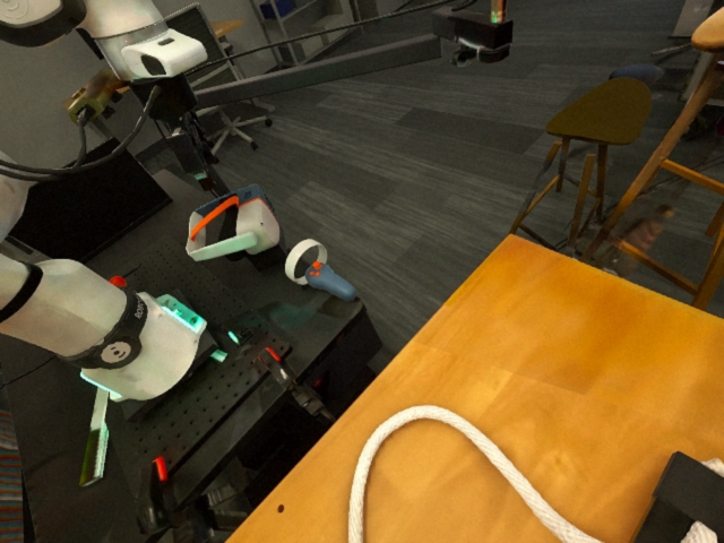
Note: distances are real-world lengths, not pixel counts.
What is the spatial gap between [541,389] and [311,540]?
1.126 ft

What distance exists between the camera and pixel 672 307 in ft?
1.444

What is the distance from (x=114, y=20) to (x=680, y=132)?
3.937 feet

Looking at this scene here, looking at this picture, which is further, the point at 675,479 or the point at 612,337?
the point at 612,337

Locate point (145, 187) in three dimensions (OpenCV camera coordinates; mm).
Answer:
(-640, -249, 958)

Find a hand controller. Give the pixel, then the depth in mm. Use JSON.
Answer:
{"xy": [321, 275], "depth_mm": 616}

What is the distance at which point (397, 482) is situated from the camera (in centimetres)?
40.6

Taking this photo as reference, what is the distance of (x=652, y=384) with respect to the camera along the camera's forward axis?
394 mm

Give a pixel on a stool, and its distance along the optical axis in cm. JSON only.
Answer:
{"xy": [710, 36], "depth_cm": 77.5}

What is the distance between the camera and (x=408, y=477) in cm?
40.5

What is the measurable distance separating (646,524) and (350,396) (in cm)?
95.7

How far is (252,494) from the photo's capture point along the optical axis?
3.476 ft

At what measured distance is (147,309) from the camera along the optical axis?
0.509m

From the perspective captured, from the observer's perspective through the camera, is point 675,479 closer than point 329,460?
Yes

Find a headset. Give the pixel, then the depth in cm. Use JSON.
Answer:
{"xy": [244, 223], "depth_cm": 61.0}

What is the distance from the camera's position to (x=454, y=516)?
37.1 centimetres

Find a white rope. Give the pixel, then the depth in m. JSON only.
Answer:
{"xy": [556, 523], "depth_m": 0.306}

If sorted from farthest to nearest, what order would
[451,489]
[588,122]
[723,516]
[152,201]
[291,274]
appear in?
[588,122] → [152,201] → [291,274] → [451,489] → [723,516]

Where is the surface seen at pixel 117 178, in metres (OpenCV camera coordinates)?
(-0.671, -0.256, 0.889)

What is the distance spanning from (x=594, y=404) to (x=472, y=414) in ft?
0.476

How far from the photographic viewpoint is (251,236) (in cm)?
60.5
